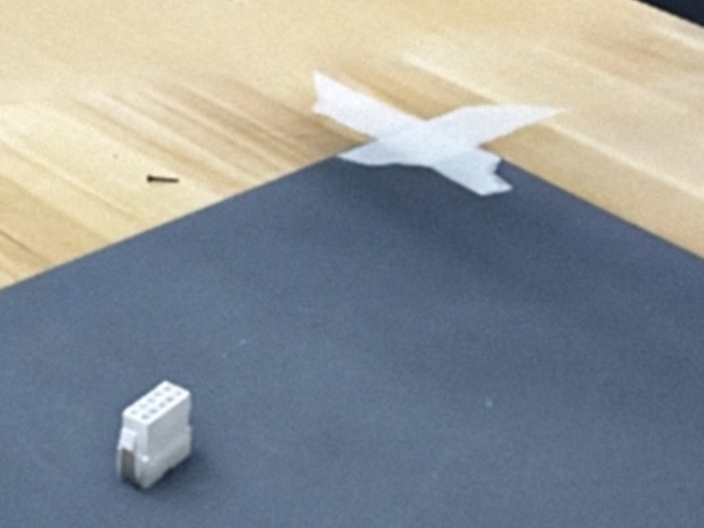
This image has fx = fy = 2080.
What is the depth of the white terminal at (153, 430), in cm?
67.0
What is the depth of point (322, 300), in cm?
77.9
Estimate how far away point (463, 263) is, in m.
0.814
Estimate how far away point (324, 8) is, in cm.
103.9
